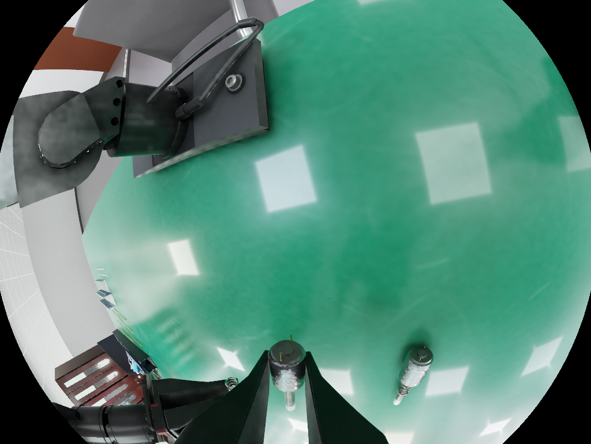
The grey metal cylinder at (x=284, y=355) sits 0.094 metres from the camera.
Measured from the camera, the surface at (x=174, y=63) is 0.536 metres away.
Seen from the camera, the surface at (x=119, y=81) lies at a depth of 0.079 metres.
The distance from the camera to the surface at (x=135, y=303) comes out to 0.431 metres.
